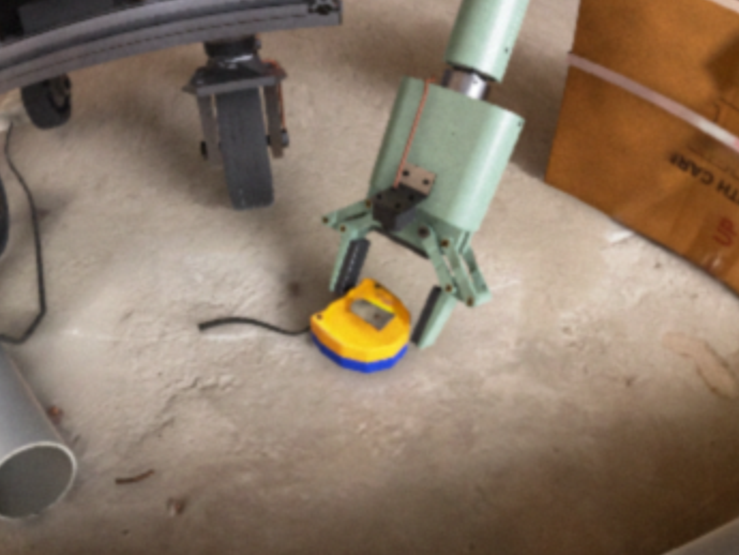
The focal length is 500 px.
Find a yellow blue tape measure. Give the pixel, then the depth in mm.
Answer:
(360, 341), 389 mm

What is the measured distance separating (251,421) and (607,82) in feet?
1.659

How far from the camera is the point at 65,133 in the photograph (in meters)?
0.763

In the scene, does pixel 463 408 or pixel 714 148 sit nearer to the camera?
pixel 463 408

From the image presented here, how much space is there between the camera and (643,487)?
0.335m

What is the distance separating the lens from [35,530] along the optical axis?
0.280 m

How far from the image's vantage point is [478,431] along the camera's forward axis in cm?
36.9

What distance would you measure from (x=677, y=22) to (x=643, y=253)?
0.271 m

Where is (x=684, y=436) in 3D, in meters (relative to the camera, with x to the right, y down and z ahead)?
(0.283, 0.125, 0.369)

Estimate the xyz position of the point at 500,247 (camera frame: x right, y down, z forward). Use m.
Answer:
(0.142, -0.035, 0.534)

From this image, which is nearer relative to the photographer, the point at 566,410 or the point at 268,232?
the point at 566,410

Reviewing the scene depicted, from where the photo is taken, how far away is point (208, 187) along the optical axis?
0.606 metres

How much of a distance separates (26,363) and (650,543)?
56.6 cm

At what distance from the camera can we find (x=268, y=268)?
1.624ft

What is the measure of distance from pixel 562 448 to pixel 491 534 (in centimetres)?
9.5

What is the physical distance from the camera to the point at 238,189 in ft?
1.569

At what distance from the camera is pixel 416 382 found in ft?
1.316

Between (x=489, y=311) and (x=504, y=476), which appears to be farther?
(x=489, y=311)
